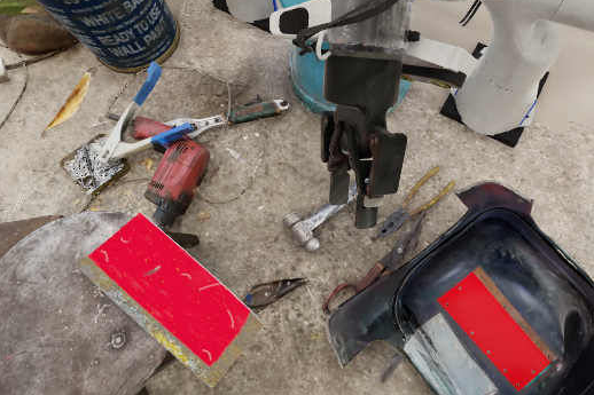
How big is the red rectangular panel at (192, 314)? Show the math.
Actual size ≈ 21.1 cm
Endpoints: (107, 239), (239, 356)
Size in the image = √((239 − 107)² + (356 − 239)²) = 176 px
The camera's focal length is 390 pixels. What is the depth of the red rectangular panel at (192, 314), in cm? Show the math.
Depth = focal length × actual size / size in the image = 390 × 21.1 / 176 = 46.8 cm
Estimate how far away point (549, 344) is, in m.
0.580
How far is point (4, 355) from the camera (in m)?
0.434
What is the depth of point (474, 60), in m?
0.376
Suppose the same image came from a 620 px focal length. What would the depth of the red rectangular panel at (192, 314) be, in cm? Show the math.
Depth = focal length × actual size / size in the image = 620 × 21.1 / 176 = 74.3 cm
